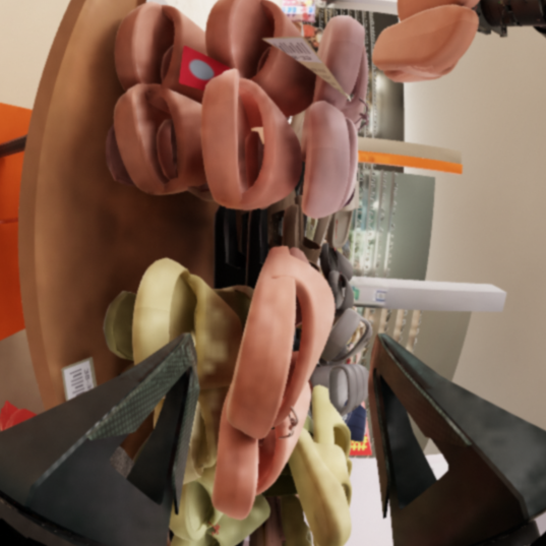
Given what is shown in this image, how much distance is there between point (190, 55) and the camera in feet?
0.494

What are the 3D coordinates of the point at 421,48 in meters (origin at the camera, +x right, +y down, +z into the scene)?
(0.194, -0.290, 0.264)

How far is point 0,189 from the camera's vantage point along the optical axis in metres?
0.313

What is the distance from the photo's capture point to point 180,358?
8.6 centimetres

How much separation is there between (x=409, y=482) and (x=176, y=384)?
82 millimetres

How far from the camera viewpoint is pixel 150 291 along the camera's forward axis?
18.0 centimetres

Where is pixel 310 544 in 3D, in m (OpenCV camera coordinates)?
(0.055, 0.438, 0.322)

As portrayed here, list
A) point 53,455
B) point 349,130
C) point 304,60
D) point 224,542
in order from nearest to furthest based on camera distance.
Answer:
point 53,455
point 304,60
point 349,130
point 224,542

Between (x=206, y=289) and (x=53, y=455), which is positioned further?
(x=206, y=289)

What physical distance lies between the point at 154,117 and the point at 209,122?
0.399 feet

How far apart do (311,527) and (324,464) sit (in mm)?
90

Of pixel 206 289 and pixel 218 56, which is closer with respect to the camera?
pixel 218 56

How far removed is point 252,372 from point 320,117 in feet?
0.560

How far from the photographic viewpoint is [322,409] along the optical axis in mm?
408

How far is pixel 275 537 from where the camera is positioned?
0.319m

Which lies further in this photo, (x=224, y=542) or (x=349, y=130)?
(x=224, y=542)

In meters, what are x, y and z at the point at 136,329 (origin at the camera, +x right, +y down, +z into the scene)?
(-0.086, 0.037, 0.170)

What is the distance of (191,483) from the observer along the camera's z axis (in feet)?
0.817

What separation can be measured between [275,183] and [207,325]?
0.409ft

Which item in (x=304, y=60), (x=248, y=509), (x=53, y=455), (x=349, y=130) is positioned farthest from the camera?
(x=349, y=130)

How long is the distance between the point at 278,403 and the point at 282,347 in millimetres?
28

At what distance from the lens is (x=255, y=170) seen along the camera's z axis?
23.8 cm

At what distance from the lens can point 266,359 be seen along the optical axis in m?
0.136
